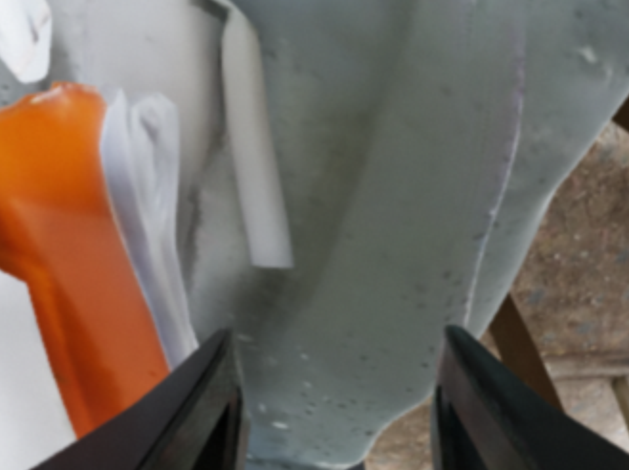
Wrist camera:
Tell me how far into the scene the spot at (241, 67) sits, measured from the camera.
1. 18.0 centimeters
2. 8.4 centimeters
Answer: 1.
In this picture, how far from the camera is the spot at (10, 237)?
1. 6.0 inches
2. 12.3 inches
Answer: 1.
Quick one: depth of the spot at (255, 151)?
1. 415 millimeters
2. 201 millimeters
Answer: 2.
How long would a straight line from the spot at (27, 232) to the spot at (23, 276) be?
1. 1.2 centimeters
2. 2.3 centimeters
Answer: 2.
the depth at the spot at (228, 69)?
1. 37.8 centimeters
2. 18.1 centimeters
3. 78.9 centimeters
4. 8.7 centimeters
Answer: 2.
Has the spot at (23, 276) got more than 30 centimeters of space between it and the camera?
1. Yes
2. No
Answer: 2.
